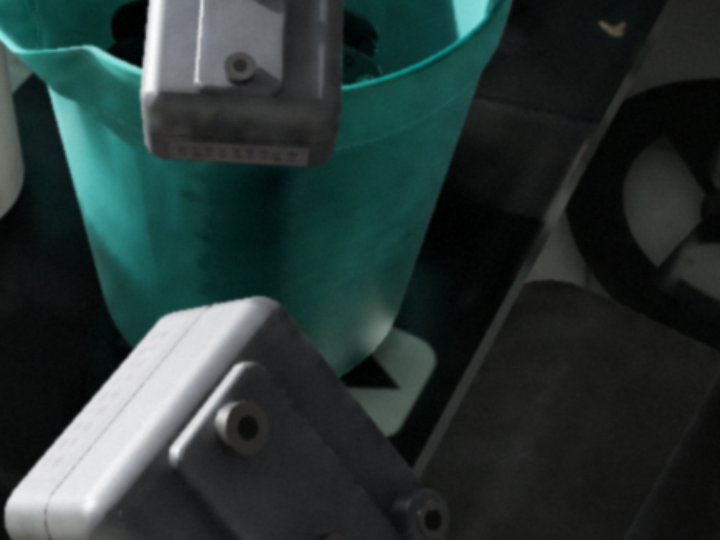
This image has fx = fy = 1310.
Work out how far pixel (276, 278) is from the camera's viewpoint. Depth: 42.0 centimeters.
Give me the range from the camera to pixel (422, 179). About 41.4 centimeters from the camera.
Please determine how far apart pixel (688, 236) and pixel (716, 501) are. They're about 75.7 centimeters apart.
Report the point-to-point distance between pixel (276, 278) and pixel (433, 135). Just about 7.0 centimeters.
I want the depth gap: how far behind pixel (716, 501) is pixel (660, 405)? 31.9 centimeters more distance.
